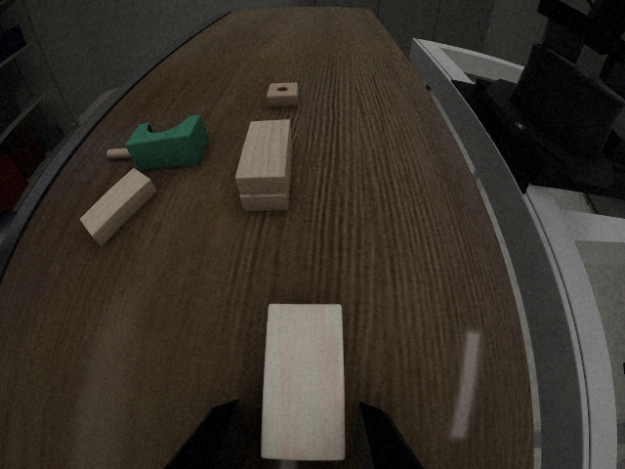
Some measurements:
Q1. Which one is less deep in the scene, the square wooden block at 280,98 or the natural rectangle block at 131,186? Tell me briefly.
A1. The natural rectangle block is nearer the lens.

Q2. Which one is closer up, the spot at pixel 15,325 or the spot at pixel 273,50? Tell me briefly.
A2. Pretty sure it's the spot at pixel 15,325.

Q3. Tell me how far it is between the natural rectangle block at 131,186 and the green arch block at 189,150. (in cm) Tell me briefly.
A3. Close to 5.0 cm.

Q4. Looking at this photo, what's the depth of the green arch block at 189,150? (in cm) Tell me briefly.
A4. 18.3 cm.

